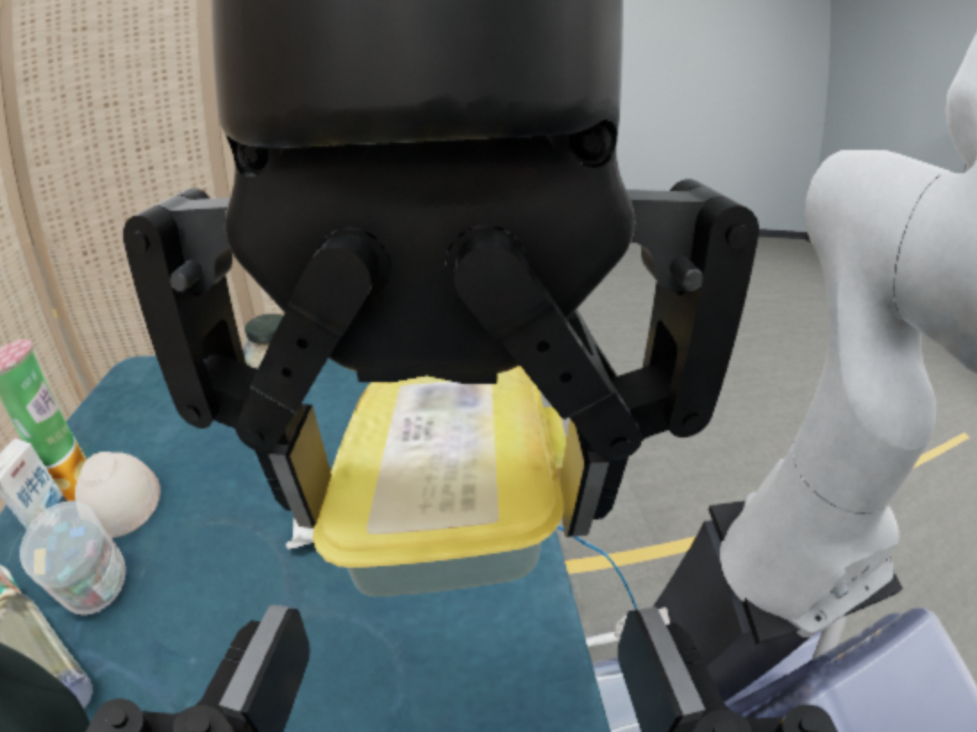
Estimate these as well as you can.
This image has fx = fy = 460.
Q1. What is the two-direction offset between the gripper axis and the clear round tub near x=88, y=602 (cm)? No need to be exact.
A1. You'd move 36 centimetres to the left and 21 centimetres down.

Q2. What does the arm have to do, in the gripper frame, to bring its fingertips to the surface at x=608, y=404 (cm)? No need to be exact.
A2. In the gripper's frame, the offset from the fingertips to the surface at x=608, y=404 is 3 centimetres to the right, 6 centimetres up and 1 centimetre forward.

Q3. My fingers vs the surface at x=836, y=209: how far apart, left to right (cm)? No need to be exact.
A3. From here, 26 centimetres to the right.

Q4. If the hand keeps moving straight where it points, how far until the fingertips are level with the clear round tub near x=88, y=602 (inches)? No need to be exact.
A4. 5 inches forward.

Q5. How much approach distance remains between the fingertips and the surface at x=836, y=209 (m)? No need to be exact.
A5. 0.16 metres from the fingertips.

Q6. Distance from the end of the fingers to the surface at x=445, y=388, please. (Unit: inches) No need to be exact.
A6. It's 4 inches.

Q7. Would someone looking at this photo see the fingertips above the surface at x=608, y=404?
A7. No.

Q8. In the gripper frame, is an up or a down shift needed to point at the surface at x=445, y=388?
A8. To aim directly at the surface at x=445, y=388, the end effector must shift, in its own frame, up.

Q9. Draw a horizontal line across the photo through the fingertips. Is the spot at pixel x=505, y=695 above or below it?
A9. The spot at pixel x=505, y=695 appears below the fingertips in the photo.

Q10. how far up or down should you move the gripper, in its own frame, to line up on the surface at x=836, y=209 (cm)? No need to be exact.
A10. The gripper's vertical error to the surface at x=836, y=209, expressed in its own frame, is 13 centimetres up.

